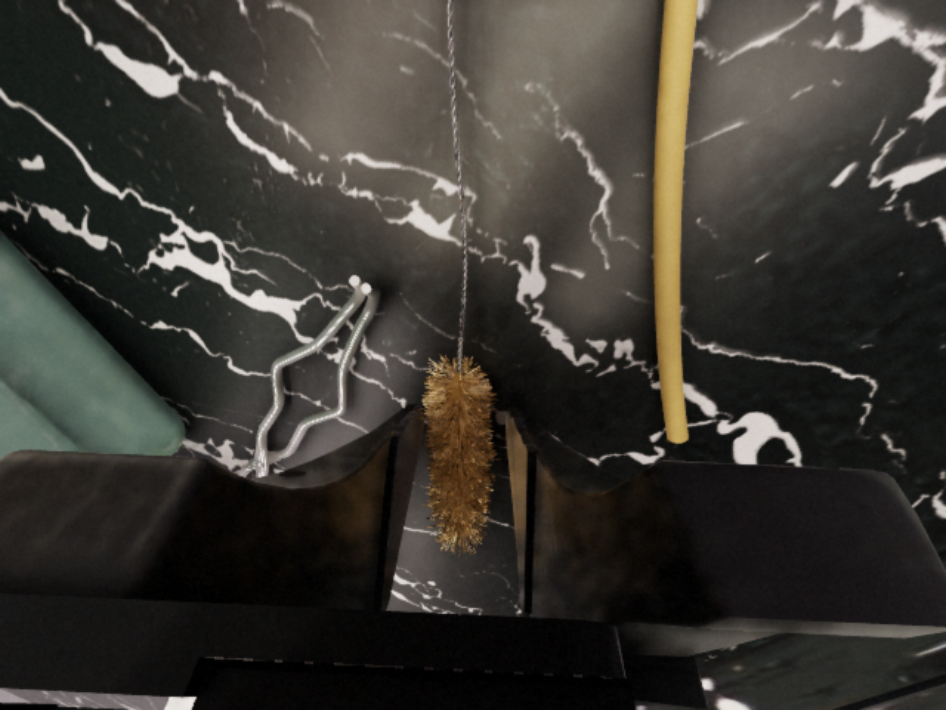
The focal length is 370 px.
gripper pushed 50 mm where it points... still short of the tan tube near (668, 166)? nope
Right or left: which way to slide the gripper toward the tan tube near (668, 166)? right
gripper pushed 80 mm where it points... still short of pixel (535, 24)? nope
Would the gripper have to move left or right to meet pixel (535, 24)? right
